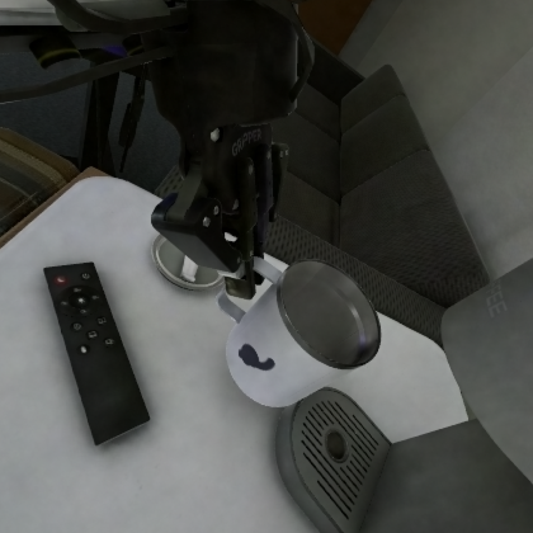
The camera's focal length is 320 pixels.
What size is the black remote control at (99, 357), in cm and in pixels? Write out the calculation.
True size ≈ 15.0 cm
Endpoints: (71, 264), (123, 434)
Apparent size = √((123 - 71)² + (434 - 264)²) = 178 px
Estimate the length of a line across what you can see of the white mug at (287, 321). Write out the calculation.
True size ≈ 12.5 cm
Endpoints: (226, 356), (357, 284)
Apparent size = √((357 - 226)² + (356 - 284)²) = 149 px
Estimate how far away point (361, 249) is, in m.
0.88
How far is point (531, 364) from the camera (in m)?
0.14
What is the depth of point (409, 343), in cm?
50.2
